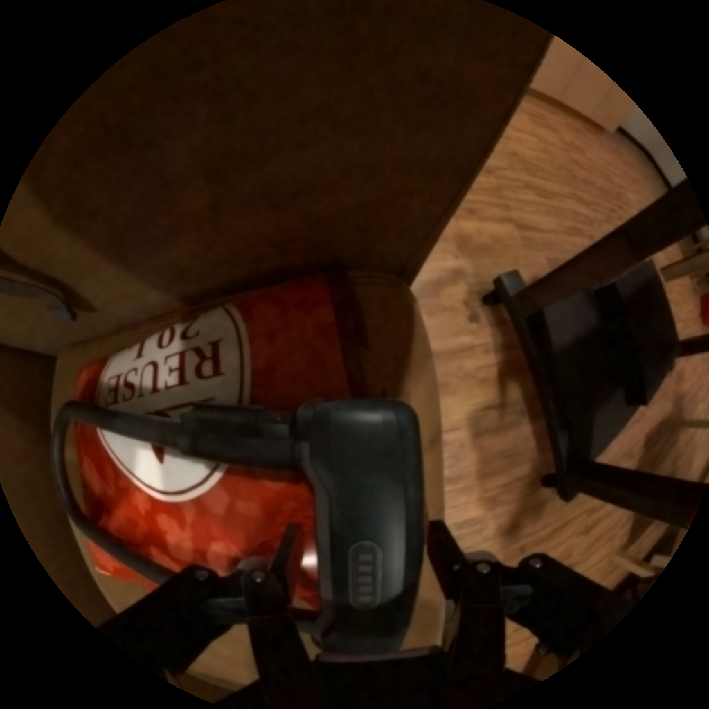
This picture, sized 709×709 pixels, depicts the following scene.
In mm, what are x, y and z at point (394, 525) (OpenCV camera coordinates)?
(14, 61, 78)

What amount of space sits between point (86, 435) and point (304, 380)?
8.00 inches

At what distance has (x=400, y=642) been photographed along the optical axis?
0.066 m

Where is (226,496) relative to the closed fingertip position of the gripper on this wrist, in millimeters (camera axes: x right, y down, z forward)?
(-79, -6, 17)

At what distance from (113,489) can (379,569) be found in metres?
0.205

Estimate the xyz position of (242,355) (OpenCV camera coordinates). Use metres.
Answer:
(-0.066, 0.001, 0.145)

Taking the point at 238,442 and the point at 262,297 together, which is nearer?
the point at 238,442

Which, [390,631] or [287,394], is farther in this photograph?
[287,394]

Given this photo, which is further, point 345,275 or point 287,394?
point 345,275

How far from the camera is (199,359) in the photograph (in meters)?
0.143

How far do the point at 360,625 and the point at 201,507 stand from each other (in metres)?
0.110

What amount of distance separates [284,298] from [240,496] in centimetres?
12.4

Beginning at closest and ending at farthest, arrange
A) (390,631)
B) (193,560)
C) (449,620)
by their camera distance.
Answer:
(390,631), (193,560), (449,620)

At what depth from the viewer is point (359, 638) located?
0.211ft

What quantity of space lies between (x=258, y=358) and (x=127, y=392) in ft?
0.358

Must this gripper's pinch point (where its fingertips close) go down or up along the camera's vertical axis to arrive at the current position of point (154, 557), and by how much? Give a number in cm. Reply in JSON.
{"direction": "down", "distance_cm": 5.9}

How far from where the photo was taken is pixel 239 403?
0.135m

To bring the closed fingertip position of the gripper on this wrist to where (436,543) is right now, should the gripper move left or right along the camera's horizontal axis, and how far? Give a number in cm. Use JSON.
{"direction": "right", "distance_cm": 2.9}

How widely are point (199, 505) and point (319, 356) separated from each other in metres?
0.120

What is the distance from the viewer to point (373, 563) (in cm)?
7.3

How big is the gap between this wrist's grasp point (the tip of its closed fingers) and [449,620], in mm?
744

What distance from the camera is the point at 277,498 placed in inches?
4.86

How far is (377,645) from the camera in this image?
63mm

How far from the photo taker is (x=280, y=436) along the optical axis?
0.092 metres

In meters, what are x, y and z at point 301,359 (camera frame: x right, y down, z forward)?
(-0.031, 0.003, 0.149)

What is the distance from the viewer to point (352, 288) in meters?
0.169

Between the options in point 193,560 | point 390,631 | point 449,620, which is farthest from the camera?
point 449,620
